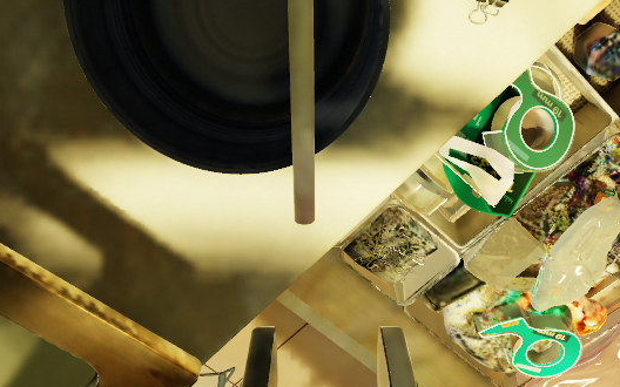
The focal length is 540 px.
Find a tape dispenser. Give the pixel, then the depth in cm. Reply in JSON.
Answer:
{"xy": [557, 354], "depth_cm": 46.4}

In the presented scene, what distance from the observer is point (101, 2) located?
0.200m

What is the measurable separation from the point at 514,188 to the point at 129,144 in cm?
28.2

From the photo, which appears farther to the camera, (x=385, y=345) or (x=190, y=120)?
(x=190, y=120)

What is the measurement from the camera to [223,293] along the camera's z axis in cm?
29.2

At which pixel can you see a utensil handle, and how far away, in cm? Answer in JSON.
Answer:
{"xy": [304, 178], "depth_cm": 19.4}

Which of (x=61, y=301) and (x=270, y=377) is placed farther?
(x=61, y=301)

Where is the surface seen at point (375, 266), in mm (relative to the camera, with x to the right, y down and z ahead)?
(57, 65, 477)

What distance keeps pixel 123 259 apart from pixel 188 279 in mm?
35

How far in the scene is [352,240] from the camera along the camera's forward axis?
18.26 inches

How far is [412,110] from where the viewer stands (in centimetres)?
24.1

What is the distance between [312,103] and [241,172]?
0.040 m

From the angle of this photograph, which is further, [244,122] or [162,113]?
[244,122]

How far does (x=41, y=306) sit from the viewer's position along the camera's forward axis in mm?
219

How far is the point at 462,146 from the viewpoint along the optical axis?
38.0 cm

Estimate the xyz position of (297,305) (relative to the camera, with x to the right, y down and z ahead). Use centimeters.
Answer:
(-0.9, 7.8, 37.7)

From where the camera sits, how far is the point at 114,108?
7.75 inches

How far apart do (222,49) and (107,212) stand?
0.345 ft

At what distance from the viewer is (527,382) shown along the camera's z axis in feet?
1.603
